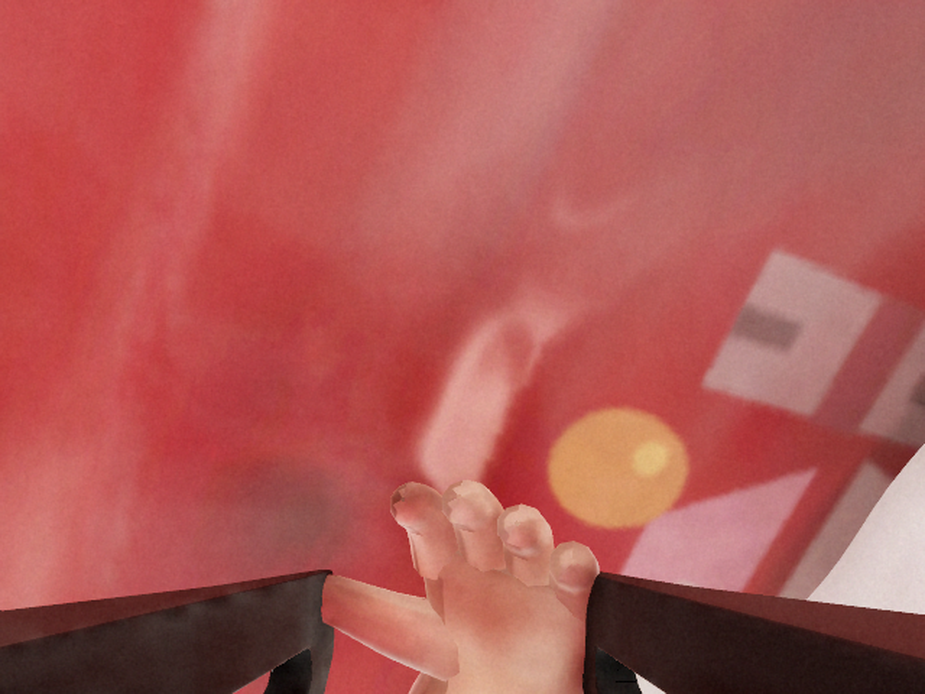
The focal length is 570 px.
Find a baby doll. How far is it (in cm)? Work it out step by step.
Pixel: (477, 568)
Edge pixels: (323, 587), (591, 587)
Apparent size = 591 - 323 = 268 px
Actual size ≈ 4.1 cm
Depth = focal length · actual size / apparent size = 570 · 4.1 / 268 = 8.7 cm
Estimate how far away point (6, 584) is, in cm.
8.0
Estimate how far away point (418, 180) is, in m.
0.097
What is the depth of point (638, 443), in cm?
11.8
